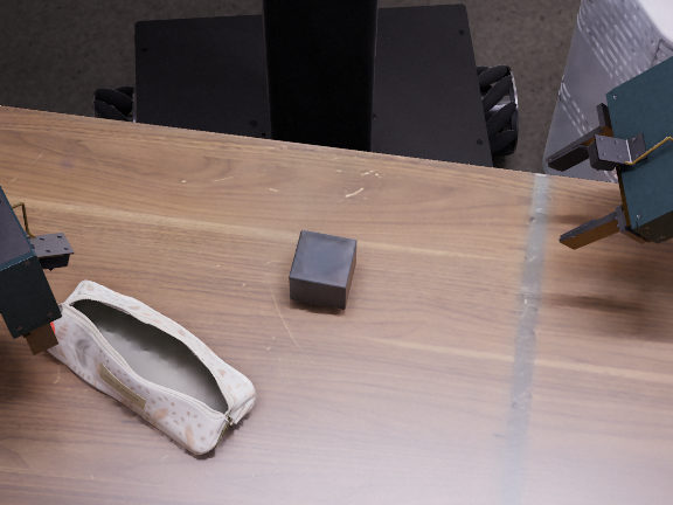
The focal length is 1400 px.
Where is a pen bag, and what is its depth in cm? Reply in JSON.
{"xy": [136, 336], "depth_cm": 134.9}
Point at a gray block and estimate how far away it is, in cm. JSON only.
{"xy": [327, 260], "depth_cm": 135.3}
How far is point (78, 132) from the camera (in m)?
1.459
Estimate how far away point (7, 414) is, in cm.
130.2
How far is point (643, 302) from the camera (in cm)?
141.2
